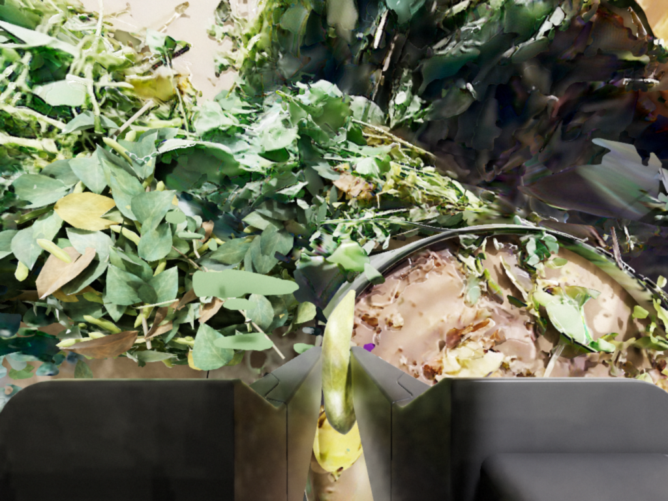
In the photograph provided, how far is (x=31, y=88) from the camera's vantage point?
0.285 metres

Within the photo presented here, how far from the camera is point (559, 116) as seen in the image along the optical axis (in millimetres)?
315

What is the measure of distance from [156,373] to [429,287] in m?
0.544

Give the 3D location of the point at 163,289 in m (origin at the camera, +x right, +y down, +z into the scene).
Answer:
(-0.207, 0.048, 0.285)

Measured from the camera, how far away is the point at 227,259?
287 mm

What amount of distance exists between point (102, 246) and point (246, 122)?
0.805 feet

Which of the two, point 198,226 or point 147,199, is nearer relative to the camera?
point 147,199

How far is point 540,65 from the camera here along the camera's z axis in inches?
10.70

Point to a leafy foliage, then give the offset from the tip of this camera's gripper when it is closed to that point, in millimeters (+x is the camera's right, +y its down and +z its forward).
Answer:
[119, 265], offset (-244, -29, 168)

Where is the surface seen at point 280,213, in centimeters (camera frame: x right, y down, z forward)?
(-6.4, -4.4, 27.7)

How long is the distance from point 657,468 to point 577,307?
180 mm

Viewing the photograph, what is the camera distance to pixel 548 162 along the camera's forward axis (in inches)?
13.41

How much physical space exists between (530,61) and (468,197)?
0.524 feet

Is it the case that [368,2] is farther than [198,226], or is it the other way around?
[198,226]

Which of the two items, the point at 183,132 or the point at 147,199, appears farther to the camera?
the point at 183,132

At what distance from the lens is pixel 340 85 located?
0.332 meters

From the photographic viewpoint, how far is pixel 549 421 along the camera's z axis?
2.9 centimetres

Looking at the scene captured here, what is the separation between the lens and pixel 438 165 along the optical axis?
329mm
